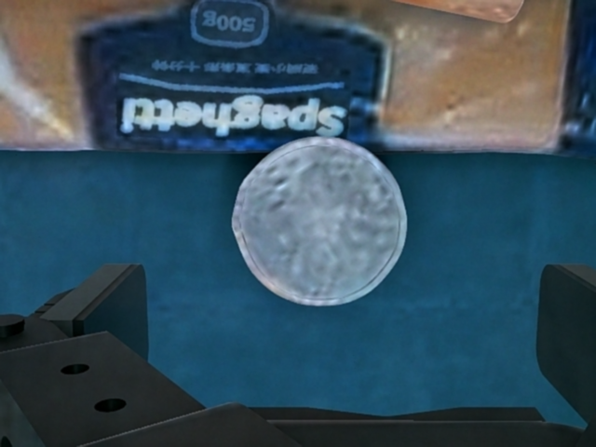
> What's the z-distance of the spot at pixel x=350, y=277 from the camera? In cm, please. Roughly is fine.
24 centimeters
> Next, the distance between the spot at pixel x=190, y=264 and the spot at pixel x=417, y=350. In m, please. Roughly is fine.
0.10 meters
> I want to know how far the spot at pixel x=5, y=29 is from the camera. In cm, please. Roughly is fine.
23 centimeters
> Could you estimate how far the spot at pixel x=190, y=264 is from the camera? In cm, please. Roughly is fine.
26 centimeters
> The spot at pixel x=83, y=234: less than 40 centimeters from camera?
Yep
